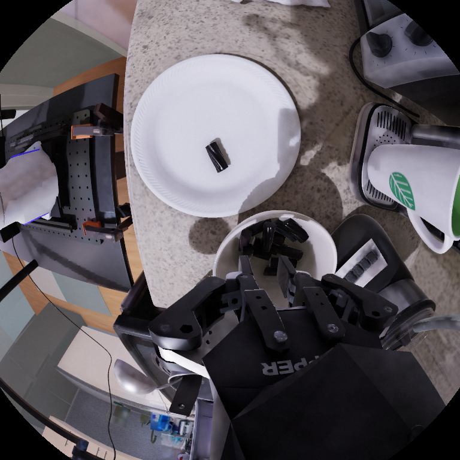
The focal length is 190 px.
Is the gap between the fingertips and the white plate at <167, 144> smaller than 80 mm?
no

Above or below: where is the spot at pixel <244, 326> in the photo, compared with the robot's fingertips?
below

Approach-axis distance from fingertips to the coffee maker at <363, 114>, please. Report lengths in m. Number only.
0.070

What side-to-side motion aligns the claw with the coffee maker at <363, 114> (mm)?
right: 164

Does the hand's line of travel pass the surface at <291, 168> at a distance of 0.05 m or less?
no

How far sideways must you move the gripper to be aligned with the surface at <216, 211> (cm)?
left: 4.3

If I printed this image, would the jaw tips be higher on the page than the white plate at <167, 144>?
no

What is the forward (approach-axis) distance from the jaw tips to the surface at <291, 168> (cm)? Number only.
8.1

